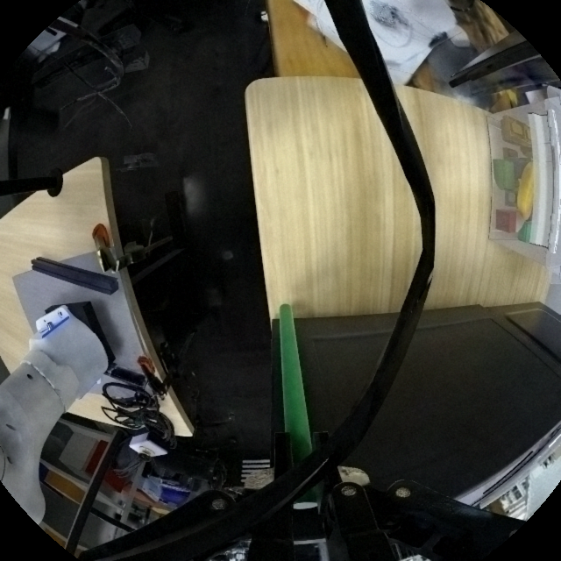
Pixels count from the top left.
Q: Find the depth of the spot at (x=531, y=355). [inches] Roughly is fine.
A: 6 in
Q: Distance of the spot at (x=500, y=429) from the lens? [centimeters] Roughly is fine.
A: 10 cm
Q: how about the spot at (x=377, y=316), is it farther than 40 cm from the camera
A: no
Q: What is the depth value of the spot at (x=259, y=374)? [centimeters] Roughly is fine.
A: 148 cm
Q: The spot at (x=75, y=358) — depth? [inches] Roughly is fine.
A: 11 in
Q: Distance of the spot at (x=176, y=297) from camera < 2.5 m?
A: yes
